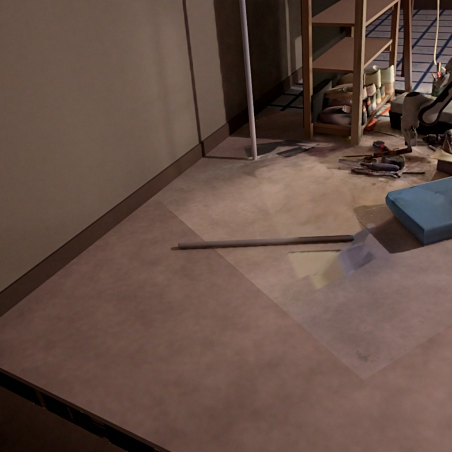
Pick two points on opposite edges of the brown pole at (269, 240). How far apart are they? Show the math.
True span ≈ 75.8 cm
Endpoints: (178, 245), (353, 237)
Apparent span = √((353 - 178)² + (245 - 237)²) = 175 px
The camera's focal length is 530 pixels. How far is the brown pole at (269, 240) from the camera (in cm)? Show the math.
Depth = focal length · true span / apparent span = 530 · 75.8 / 175 = 229.6 cm
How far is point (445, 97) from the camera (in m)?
2.55
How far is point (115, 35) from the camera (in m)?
2.34
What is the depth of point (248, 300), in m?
2.03
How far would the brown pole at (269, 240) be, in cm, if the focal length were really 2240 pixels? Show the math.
Depth = focal length · true span / apparent span = 2240 · 75.8 / 175 = 970.2 cm
